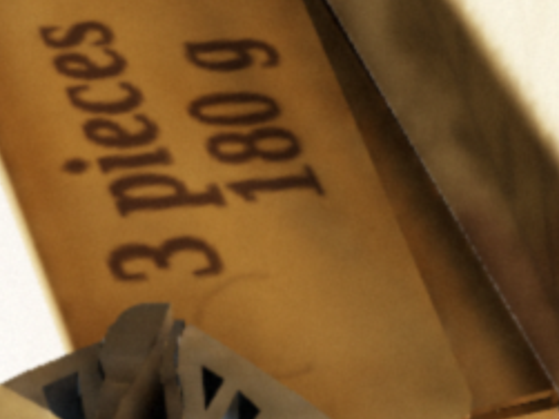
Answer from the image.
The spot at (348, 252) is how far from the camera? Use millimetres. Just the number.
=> 210
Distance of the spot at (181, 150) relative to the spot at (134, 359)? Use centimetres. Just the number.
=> 5.9
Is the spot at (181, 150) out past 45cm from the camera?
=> No
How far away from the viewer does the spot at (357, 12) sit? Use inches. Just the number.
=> 9.1
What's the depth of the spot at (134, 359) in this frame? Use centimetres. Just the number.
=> 16.4
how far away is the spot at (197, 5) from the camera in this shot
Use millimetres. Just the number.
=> 238
